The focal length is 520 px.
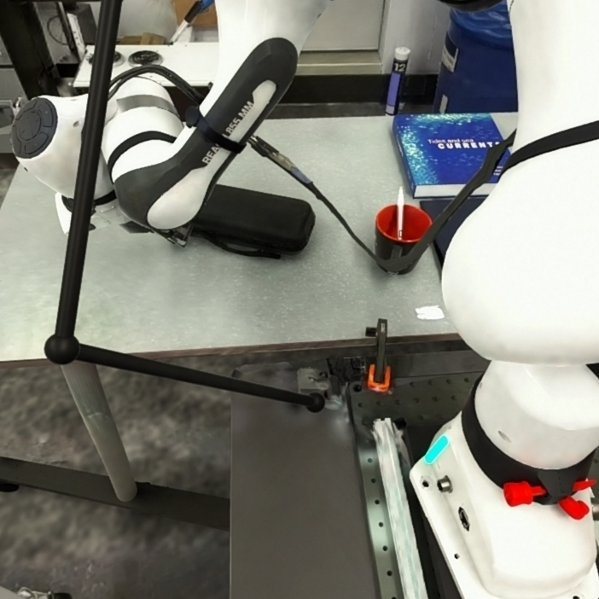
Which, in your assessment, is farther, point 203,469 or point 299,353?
point 299,353

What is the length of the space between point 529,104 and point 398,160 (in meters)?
0.75

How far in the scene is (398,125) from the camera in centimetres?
108.6

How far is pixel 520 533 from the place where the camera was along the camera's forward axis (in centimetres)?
46.2

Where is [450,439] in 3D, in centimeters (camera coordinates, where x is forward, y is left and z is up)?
(51.7, -15.2, -14.1)

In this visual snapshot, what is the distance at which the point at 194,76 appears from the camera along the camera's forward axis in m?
1.86

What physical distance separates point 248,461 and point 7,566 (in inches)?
39.25

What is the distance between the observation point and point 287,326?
790 millimetres

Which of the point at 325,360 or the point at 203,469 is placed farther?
the point at 203,469

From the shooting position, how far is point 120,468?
1.12 meters

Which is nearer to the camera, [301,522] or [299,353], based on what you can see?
[301,522]

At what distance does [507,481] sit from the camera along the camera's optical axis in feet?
1.50

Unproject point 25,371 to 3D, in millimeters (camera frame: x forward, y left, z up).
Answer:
(1614, 849, -224)

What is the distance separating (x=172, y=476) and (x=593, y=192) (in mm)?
1344

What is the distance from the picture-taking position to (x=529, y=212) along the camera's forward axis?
0.29 metres

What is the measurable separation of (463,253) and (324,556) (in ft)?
1.38

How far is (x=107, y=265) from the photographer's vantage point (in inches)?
34.17
